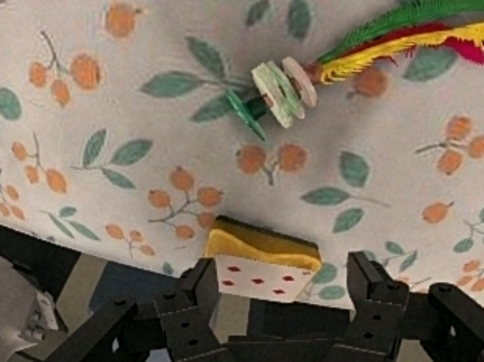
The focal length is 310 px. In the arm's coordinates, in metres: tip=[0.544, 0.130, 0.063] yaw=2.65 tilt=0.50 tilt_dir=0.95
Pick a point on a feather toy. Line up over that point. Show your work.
Feather toy: pixel (272, 91)
Where the gripper would land: (287, 164)
Error right in the picture ≈ -0.005 m
Error up in the picture ≈ 0.070 m
Picture right, in the arm's axes = (cos(yaw), sin(yaw)) = (cos(2.65), sin(2.65)) = (-0.882, 0.472)
Picture up, in the arm's axes = (-sin(yaw), cos(yaw)) = (-0.472, -0.882)
Move = error right × picture right + error up × picture up = -0.005 × (-0.882, 0.472) + 0.070 × (-0.472, -0.882) = (-0.029, -0.064) m
Target = tip + move = (0.544, 0.130) + (-0.029, -0.064) = (0.515, 0.066) m
Distance to move = √((-0.029)² + (-0.064)²) = 0.070 m
Already lined up (within 0.02 m)? 0.070 ≥ 0.02, so no
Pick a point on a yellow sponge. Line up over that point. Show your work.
Yellow sponge: pixel (295, 255)
Where the gripper would land: (287, 164)
Error right in the picture ≈ 0.005 m
Error up in the picture ≈ -0.073 m
Picture right, in the arm's axes = (cos(yaw), sin(yaw)) = (cos(2.65), sin(2.65)) = (-0.882, 0.472)
Picture up, in the arm's axes = (-sin(yaw), cos(yaw)) = (-0.472, -0.882)
Move = error right × picture right + error up × picture up = 0.005 × (-0.882, 0.472) + (-0.073) × (-0.472, -0.882) = (0.030, 0.067) m
Target = tip + move = (0.544, 0.130) + (0.030, 0.067) = (0.574, 0.197) m
Distance to move = √(0.030² + 0.067²) = 0.073 m
Already lined up (within 0.02 m)? 0.073 ≥ 0.02, so no
